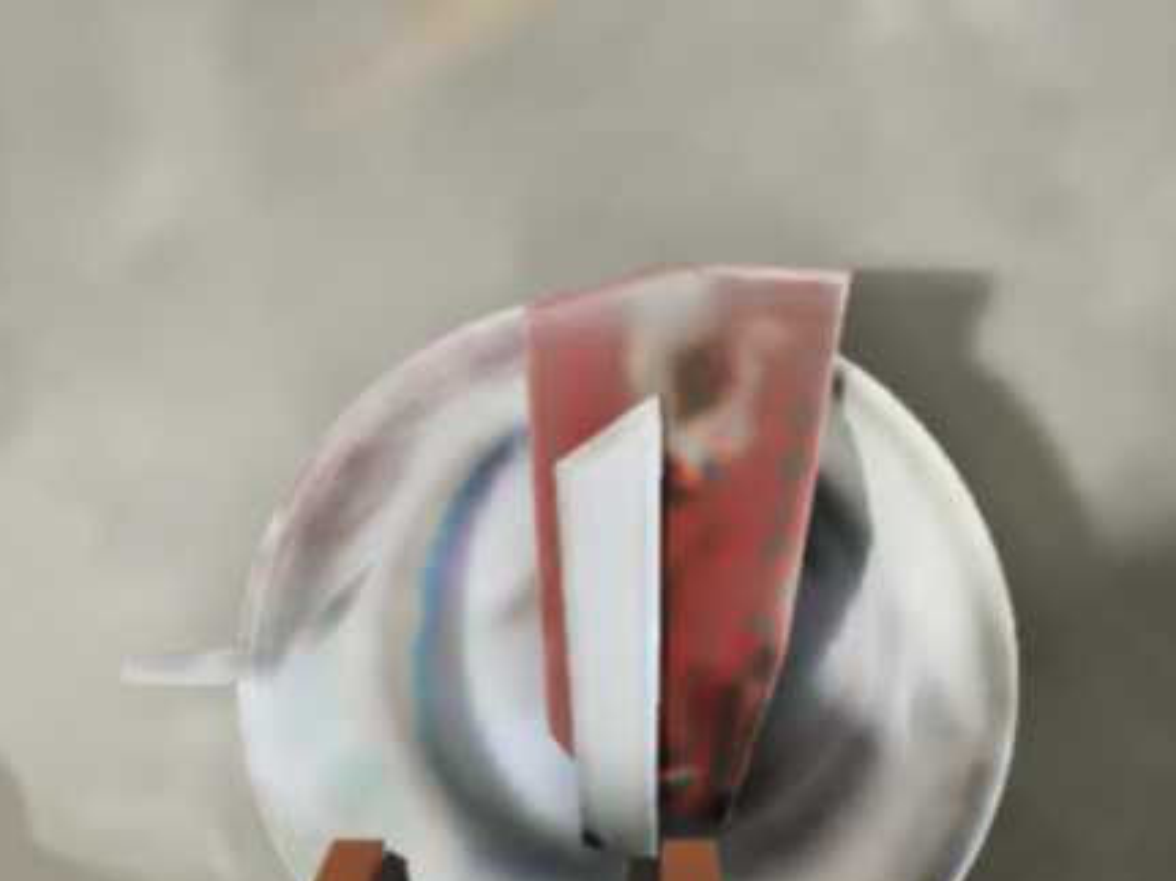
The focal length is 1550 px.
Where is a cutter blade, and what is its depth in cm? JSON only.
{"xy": [596, 609], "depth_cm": 18.4}
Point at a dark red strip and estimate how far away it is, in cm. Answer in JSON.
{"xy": [708, 328], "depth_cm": 16.2}
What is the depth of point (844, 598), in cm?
20.8
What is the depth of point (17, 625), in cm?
21.3
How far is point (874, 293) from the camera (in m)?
0.212
